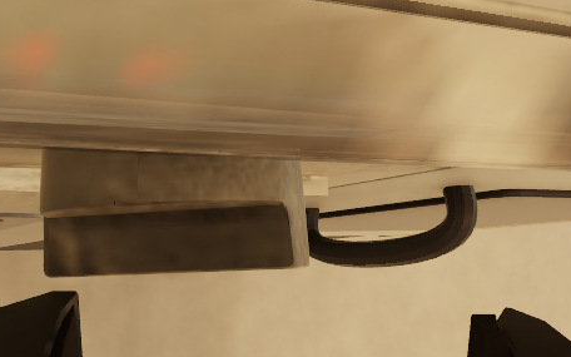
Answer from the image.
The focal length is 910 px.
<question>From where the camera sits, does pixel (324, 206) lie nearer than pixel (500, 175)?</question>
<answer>no</answer>
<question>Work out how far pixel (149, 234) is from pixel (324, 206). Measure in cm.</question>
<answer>19.5 cm</answer>
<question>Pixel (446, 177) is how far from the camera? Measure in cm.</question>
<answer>23.8 cm</answer>
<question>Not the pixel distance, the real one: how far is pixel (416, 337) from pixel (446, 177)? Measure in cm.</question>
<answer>74.4 cm</answer>
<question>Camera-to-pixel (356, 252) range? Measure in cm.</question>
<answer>30.1 cm</answer>
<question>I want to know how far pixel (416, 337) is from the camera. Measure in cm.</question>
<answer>95.5 cm</answer>
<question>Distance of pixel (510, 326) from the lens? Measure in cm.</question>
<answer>10.8 cm</answer>
